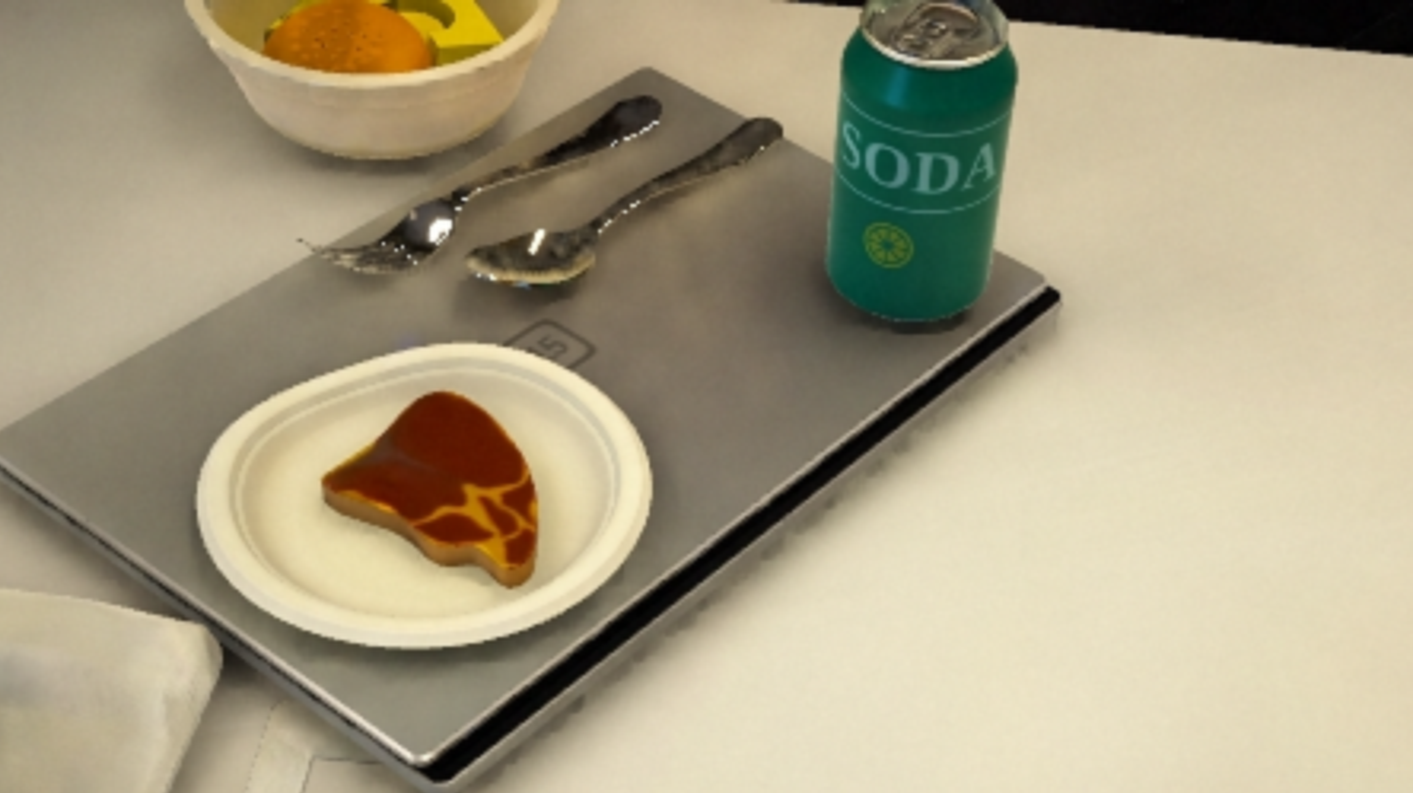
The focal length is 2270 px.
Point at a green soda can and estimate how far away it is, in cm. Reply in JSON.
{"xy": [914, 74], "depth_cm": 80.8}
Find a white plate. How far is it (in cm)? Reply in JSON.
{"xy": [577, 485], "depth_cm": 80.8}
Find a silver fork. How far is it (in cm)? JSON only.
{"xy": [631, 113], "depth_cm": 97.1}
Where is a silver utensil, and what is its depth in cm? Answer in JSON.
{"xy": [568, 259], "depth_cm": 89.8}
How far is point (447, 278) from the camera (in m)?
0.887
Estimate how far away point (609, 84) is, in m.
1.020
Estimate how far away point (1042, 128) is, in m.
1.025
